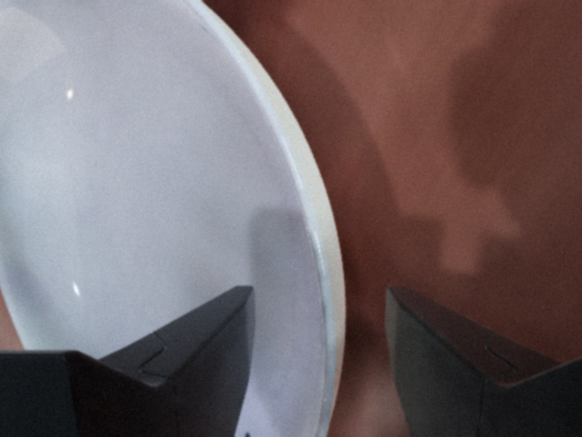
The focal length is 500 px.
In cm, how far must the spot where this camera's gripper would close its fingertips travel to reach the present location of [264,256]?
4.4

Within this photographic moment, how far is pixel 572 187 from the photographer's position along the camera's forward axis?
104 millimetres

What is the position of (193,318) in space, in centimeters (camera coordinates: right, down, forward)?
(-1.7, 1.8, 9.0)

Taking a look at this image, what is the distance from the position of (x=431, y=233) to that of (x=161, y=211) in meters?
0.103

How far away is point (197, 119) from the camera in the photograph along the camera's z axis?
0.162m

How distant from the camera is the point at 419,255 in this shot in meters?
0.130

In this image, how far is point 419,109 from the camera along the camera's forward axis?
0.397 ft

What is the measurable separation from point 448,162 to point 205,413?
0.259ft

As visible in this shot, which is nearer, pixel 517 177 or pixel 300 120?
pixel 517 177

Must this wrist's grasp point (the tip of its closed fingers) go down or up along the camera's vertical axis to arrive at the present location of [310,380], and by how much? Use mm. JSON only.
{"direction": "down", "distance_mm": 25}

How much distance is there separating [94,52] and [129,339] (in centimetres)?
11.4

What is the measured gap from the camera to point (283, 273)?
15.4cm

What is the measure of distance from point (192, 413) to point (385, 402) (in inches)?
3.62

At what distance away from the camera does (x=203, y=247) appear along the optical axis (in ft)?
0.578

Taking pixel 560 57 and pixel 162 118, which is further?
pixel 162 118

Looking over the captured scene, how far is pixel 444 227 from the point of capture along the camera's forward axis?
4.89 inches

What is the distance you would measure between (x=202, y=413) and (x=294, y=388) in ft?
0.260

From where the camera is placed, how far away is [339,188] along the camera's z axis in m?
0.142

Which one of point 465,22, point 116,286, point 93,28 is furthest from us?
point 116,286

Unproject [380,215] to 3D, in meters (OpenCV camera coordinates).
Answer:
(0.024, -0.001, 0.135)

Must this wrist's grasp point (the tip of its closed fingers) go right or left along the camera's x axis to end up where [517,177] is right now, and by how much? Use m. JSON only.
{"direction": "right", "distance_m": 0.044}

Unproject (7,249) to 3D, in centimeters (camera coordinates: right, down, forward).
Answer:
(-11.9, 1.3, 21.6)

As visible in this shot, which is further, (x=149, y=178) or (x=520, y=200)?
(x=149, y=178)

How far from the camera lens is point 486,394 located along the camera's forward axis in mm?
63

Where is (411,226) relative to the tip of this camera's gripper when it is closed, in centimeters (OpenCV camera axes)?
(2.5, -1.9, 1.3)

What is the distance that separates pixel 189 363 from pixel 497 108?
0.276 ft

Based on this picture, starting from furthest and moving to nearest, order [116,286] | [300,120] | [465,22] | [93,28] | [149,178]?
[116,286] > [149,178] > [93,28] > [300,120] > [465,22]
